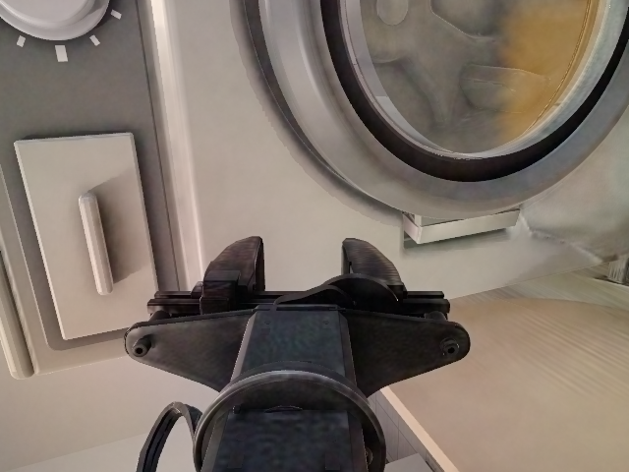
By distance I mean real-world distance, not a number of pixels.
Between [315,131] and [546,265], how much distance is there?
0.682 ft

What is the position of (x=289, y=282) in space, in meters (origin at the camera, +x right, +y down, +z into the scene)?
(-0.014, 0.026, 0.259)

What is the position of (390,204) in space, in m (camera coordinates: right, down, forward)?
(0.042, -0.017, 0.252)

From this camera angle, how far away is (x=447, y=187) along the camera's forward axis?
0.254m

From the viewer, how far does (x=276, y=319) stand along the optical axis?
128 mm

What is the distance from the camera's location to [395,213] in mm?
271

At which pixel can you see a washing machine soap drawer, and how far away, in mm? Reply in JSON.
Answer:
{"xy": [121, 279], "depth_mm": 236}

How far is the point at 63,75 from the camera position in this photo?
20.4 centimetres

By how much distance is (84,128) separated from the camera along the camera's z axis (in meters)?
0.213

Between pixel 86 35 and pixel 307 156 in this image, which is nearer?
pixel 86 35

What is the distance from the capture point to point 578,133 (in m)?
0.280

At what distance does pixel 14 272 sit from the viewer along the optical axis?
0.734ft

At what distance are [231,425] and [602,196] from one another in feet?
1.089

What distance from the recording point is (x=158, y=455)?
0.119 m

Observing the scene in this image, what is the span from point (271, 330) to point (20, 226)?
0.160 m

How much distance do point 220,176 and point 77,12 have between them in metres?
0.088

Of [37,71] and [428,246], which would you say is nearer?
[37,71]

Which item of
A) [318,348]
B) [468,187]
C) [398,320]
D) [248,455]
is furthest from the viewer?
[468,187]
